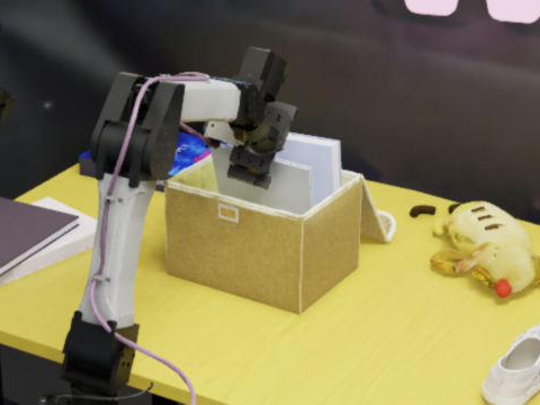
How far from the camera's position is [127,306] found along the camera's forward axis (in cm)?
180.2

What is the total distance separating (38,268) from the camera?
2307mm

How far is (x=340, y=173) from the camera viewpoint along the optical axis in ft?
7.451

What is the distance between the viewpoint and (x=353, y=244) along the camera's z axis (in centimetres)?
229.3

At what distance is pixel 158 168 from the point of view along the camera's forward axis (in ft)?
5.780

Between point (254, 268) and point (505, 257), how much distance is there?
1.292ft

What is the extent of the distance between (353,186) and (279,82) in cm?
26.3

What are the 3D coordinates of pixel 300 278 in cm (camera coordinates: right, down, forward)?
(4.7, 11.7, 215.2)

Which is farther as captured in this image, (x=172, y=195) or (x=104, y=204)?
(x=172, y=195)

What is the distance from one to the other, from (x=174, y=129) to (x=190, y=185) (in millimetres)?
513

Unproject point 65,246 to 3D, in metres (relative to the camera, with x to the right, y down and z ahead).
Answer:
(-0.342, 0.075, 2.341)

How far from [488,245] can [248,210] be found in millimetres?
392

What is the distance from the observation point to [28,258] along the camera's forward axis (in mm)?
2287

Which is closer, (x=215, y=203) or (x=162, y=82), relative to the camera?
(x=162, y=82)

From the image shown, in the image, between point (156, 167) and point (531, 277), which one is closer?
point (156, 167)

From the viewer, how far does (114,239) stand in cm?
177.4

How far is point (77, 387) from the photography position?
5.953 feet
